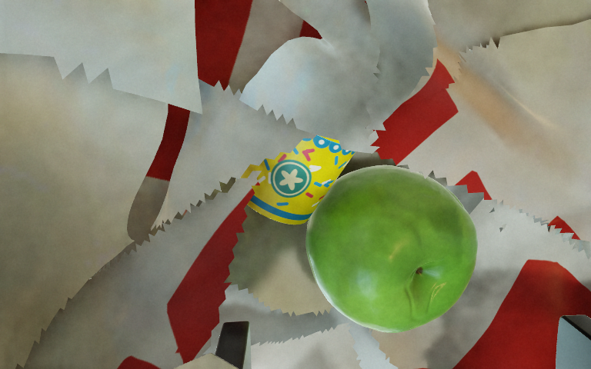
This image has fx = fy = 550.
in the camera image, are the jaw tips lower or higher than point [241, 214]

lower

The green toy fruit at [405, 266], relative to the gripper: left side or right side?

right

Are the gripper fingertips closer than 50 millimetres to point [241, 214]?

no

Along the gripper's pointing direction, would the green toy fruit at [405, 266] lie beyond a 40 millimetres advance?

yes

